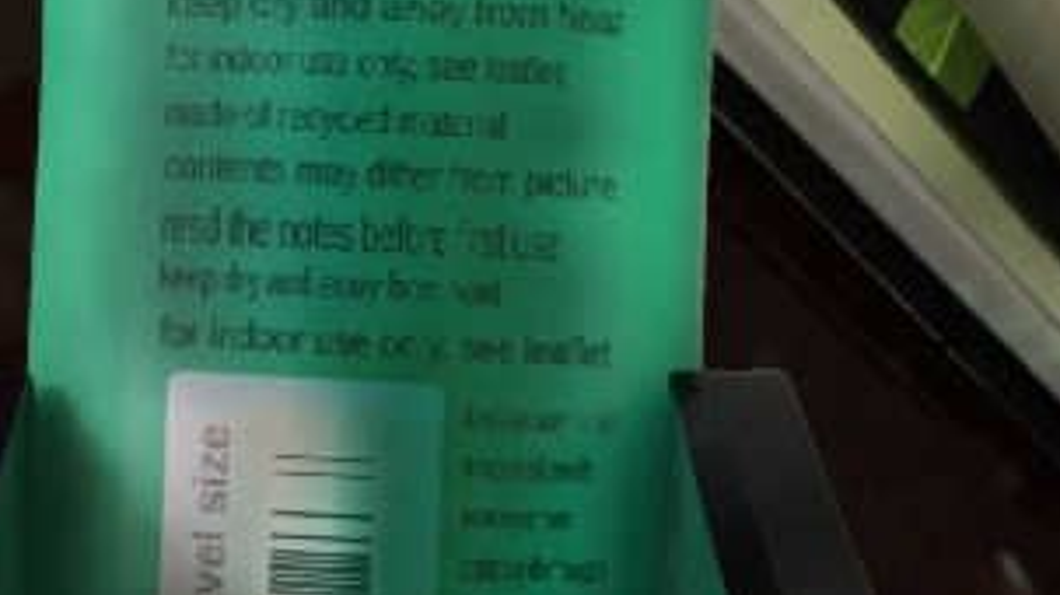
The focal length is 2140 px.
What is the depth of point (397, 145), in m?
0.118
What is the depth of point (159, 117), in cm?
12.0
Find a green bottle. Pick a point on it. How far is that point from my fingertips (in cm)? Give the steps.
Where the fingertips would meet: at (349, 507), depth ≈ 13.1 cm
Green bottle: at (446, 281), depth ≈ 11.9 cm
Forward = object depth - fingertip depth = 11.9 - 13.1 = -1.2 cm
Right of the fingertips ≈ 0.5 cm
Down from the fingertips ≈ -1.3 cm
Total distance = √(forward² + right² + down²) = √((-1.2)² + 0.5² + (-1.3)²) = 1.8 cm
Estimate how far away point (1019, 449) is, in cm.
20.3
